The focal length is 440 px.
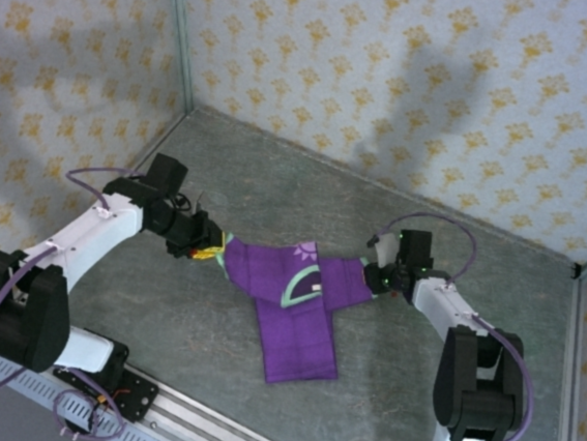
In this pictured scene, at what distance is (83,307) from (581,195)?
45.20 inches

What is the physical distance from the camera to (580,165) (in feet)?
3.22

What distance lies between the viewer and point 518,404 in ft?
1.82

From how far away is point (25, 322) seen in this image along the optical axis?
1.608ft

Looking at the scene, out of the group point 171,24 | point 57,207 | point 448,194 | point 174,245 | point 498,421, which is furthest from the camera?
point 448,194

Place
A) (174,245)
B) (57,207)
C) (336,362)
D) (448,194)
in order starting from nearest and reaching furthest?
(174,245)
(336,362)
(57,207)
(448,194)

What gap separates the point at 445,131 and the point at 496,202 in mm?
250

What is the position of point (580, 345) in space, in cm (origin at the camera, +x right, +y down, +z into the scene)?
(70.0, 30.5, 108.4)

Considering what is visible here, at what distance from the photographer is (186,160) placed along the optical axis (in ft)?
3.92

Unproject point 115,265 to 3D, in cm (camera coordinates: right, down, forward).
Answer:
(-40.4, 10.2, 99.6)

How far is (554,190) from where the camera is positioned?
1.06 metres

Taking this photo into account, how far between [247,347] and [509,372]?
528 millimetres

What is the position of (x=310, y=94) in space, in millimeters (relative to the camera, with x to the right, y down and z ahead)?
(43, -326, 1149)

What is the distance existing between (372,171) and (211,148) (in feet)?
1.50

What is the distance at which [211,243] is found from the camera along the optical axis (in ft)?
2.70

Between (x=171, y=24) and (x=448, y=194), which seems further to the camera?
(x=448, y=194)

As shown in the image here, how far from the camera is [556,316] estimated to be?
3.489ft

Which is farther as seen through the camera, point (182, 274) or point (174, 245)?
point (182, 274)

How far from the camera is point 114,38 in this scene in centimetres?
94.8

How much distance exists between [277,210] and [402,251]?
1.254 ft

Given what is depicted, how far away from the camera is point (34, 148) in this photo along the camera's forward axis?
864 mm

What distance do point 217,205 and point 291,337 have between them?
391 millimetres

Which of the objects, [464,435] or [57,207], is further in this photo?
[57,207]
